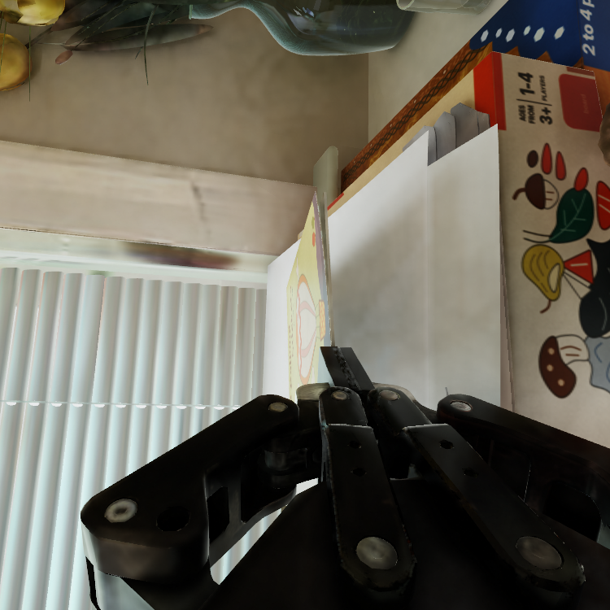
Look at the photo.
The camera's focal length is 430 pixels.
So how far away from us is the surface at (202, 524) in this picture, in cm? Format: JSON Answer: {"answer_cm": 7.6}
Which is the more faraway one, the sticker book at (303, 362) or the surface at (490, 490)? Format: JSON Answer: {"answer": "sticker book at (303, 362)"}
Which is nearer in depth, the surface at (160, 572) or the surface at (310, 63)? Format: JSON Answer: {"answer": "surface at (160, 572)"}
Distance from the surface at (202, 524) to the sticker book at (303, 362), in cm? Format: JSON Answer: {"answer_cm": 16.4}
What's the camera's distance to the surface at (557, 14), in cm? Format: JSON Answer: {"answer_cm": 21.4}
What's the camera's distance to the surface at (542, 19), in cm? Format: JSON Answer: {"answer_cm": 22.3}
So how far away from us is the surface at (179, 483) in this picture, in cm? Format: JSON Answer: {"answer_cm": 8.6}
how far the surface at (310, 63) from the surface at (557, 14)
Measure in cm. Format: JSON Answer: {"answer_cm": 35.8}
